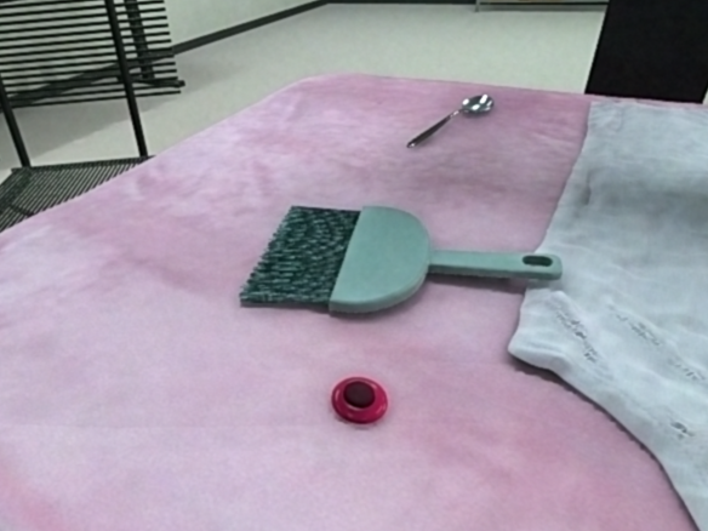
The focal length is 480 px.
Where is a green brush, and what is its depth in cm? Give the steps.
Position in the image: (314, 253)
Endpoints: (262, 258), (561, 261)
Size in pixels = sqrt((561 - 262)**2 + (261 - 258)**2) = 299 px
Real size ~ 19.0 cm
Depth = focal length * real size / size in pixels = 480 * 19.0 / 299 = 30.5 cm
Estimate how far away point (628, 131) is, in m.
0.466
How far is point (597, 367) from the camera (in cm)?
23.4
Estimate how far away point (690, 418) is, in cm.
20.8
